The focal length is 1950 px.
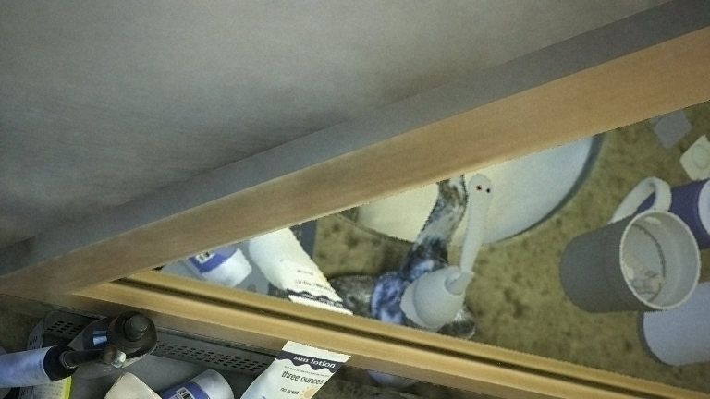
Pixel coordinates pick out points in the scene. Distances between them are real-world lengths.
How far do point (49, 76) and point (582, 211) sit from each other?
0.315 meters

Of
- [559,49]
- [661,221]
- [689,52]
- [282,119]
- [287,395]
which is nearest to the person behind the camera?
[689,52]

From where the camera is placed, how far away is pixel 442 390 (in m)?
1.689

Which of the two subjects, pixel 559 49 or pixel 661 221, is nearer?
pixel 559 49

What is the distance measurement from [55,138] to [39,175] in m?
0.098

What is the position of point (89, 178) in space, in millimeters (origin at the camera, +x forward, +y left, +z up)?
(1173, 160, 13)

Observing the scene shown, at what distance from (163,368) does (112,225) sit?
40.5cm

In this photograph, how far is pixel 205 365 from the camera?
1.640m

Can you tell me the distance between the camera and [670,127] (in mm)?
920

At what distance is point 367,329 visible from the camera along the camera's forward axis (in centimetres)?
153.7

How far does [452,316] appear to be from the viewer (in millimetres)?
1442

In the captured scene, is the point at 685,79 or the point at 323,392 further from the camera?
the point at 323,392

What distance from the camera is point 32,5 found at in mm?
862

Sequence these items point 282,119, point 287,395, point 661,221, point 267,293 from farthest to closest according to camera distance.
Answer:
point 287,395 > point 267,293 > point 661,221 > point 282,119

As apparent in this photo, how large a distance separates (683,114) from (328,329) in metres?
0.684

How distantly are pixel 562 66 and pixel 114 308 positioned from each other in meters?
0.738

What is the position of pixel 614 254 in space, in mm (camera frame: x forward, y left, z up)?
(1186, -158, -34)

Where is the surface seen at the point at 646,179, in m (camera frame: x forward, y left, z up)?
(1.013, -0.152, 0.010)

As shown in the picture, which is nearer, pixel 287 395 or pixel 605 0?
pixel 605 0

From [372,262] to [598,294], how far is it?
154mm

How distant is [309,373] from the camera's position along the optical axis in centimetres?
156.9

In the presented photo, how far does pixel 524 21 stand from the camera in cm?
80.2

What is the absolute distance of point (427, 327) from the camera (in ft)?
4.914
